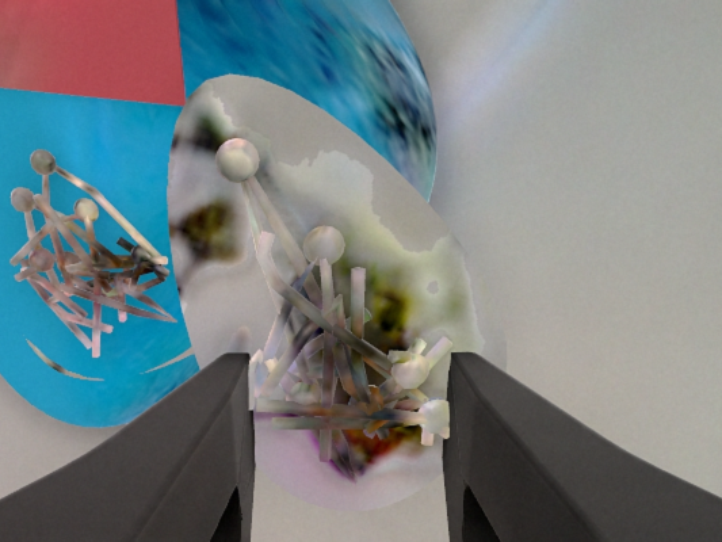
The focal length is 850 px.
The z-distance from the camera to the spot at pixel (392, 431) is 9.4 cm.
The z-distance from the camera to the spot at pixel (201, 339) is 8.7 cm.
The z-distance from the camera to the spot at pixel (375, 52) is 12.3 cm.
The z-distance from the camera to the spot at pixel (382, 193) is 8.0 cm.
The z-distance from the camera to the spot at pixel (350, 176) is 7.9 cm.
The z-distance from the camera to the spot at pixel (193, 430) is 6.1 cm.
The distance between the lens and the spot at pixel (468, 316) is 8.7 cm.
